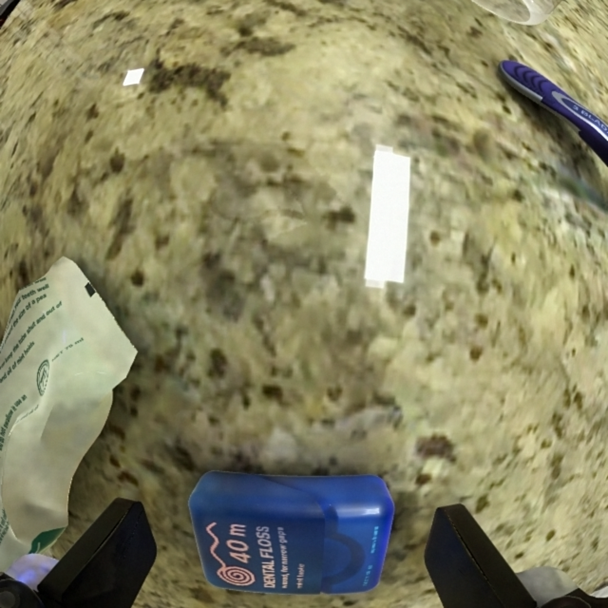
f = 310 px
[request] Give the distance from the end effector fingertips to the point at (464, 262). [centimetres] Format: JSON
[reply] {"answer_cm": 8.5}
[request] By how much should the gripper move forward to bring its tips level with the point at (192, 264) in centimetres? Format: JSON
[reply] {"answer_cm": 1.0}
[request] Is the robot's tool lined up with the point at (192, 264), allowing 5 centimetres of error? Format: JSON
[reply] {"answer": false}
